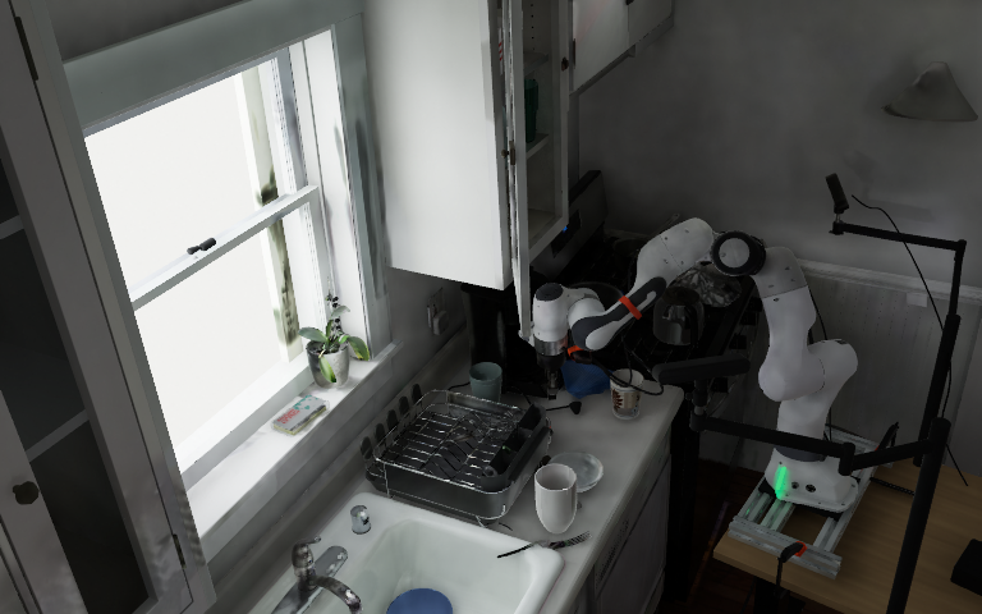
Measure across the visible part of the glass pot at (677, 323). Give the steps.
Actual span ≈ 17.9 cm
Edges: (675, 345), (682, 285)
Span in the image = √((682 − 675)² + (345 − 285)²) = 60 px
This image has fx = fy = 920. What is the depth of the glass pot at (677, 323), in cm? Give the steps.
Depth = focal length × actual span / span in the image = 920 × 17.9 / 60 = 274.5 cm
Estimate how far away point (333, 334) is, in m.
2.174
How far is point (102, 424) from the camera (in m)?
1.121
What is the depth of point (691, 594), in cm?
310.5
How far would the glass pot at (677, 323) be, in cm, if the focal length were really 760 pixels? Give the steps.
Depth = focal length × actual span / span in the image = 760 × 17.9 / 60 = 226.7 cm
